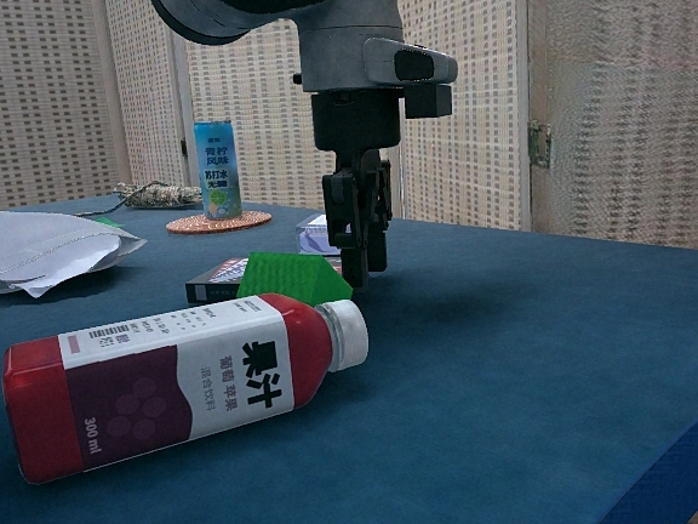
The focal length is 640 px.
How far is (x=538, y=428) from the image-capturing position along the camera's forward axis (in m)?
0.317

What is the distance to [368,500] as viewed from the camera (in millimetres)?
273

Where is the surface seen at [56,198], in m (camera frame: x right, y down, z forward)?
(-0.766, -0.167, 1.731)

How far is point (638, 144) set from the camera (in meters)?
0.762

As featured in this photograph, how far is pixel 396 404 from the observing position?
1.172 ft

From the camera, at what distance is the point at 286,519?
0.871 ft

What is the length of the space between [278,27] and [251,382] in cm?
107.9

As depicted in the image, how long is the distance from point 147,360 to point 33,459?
63mm

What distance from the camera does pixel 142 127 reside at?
5.357 ft

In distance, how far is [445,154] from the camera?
1033 mm

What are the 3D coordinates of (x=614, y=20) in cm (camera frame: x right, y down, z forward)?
(31.5, -28.7, 73.6)

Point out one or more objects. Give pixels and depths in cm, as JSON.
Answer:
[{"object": "white bag", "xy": [36, 233], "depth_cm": 69.8}, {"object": "round woven coaster", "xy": [229, 226], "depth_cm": 92.9}, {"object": "blue drink can", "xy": [227, 198], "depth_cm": 97.0}, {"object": "red juice bottle", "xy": [172, 356], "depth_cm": 31.7}]

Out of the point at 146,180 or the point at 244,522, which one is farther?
the point at 146,180

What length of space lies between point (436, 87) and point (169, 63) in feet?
3.509

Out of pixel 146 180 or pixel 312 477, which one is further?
pixel 146 180

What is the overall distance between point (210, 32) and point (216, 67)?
0.852 metres

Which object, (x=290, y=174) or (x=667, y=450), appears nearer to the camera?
(x=667, y=450)

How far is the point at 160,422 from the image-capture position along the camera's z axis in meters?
0.320
